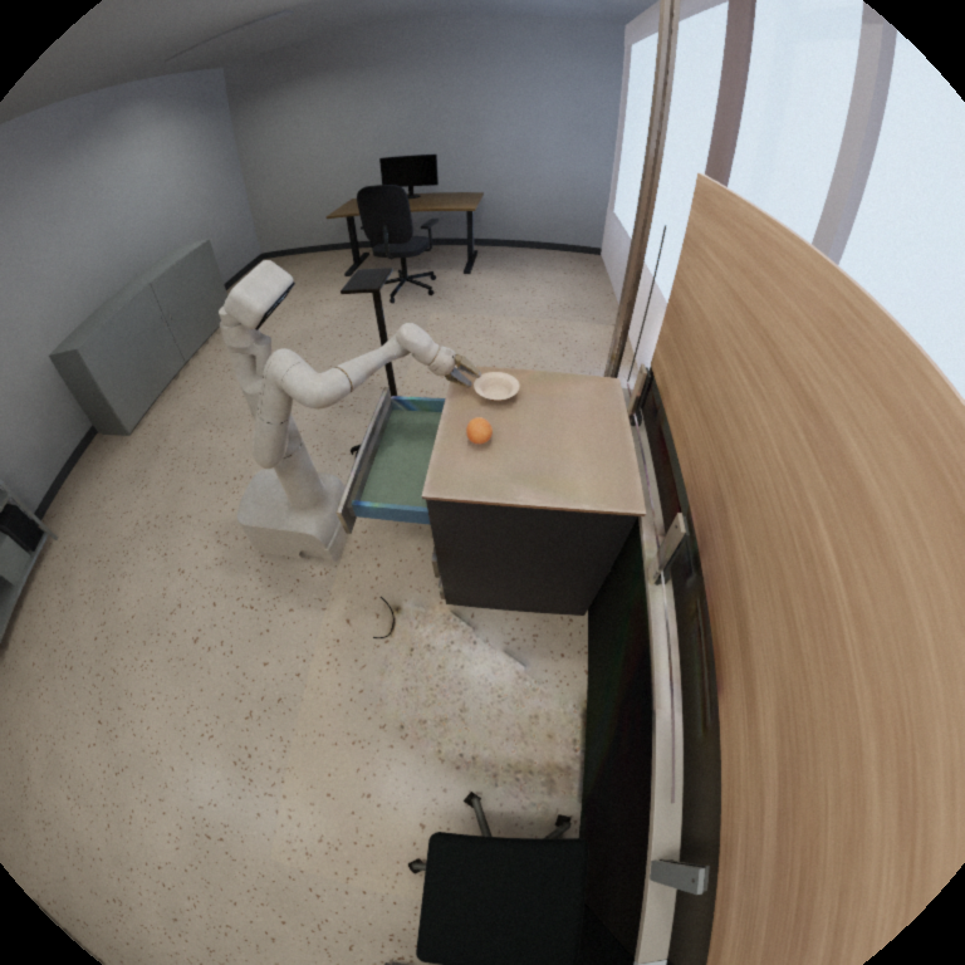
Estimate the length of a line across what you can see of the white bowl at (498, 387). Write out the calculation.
Physical size ≈ 15.5 cm
Opposite edges: (474, 386), (519, 386)
Size in pixels = 519 - 474 = 45 px
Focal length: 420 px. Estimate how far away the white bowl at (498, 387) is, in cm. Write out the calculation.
Distance = focal length · physical size / size in pixels = 420 · 15.5 / 45 = 144.7 cm
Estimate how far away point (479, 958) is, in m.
0.599
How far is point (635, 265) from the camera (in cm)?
122.8
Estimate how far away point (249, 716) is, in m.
1.444
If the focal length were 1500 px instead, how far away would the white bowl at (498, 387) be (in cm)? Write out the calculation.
Distance = focal length · physical size / size in pixels = 1500 · 15.5 / 45 = 516.7 cm
